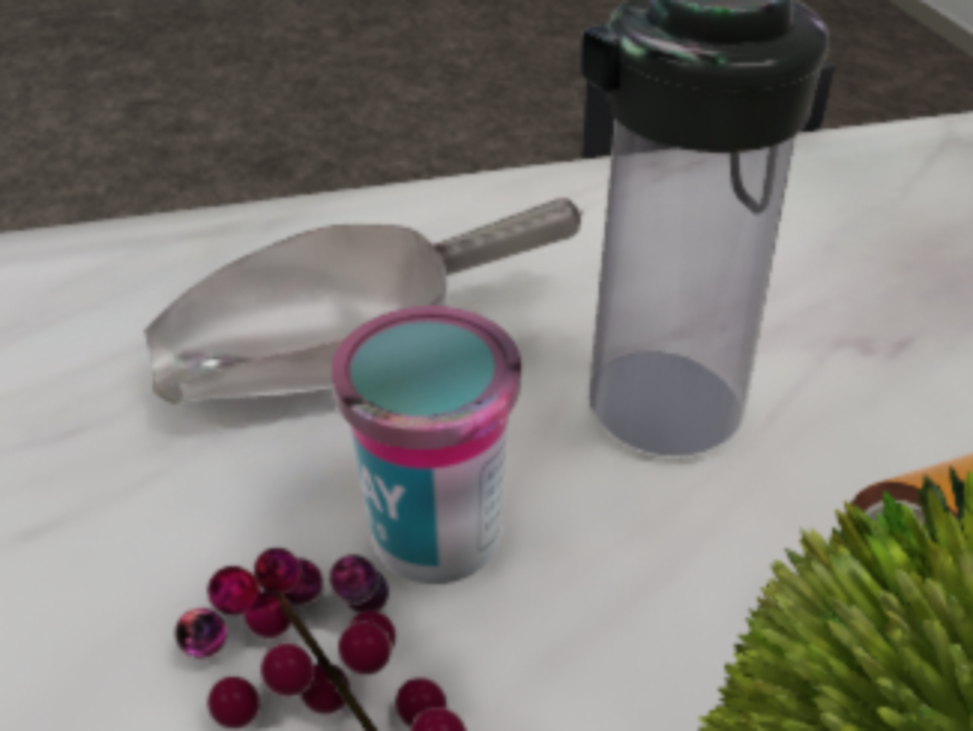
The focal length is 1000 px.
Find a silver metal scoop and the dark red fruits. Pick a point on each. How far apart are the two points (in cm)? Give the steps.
Silver metal scoop: at (276, 325), depth ≈ 53.3 cm
Dark red fruits: at (199, 639), depth ≈ 37.8 cm
Gap across the image ≈ 12.5 cm
Depth gap = 53.3 − 37.8 = 15.5 cm
Straight-line distance = √(gap across the image² + depth gap²) = √(12.5² + 15.5²) = 19.9 cm
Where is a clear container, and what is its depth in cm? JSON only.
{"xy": [681, 286], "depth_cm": 40.6}
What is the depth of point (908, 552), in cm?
16.5
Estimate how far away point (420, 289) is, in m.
0.530
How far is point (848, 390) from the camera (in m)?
0.506
